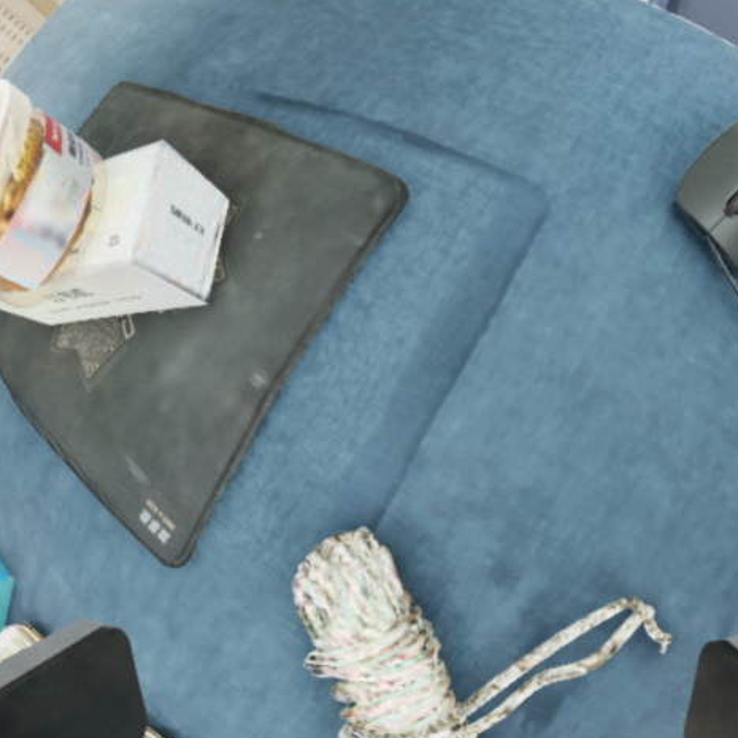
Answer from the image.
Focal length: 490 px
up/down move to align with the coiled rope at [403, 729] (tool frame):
76 millimeters down
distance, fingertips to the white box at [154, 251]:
190 millimeters
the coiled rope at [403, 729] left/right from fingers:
9 millimeters to the left
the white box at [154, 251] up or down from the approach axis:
up
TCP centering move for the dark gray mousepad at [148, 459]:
141 millimeters to the left / 18 millimeters up
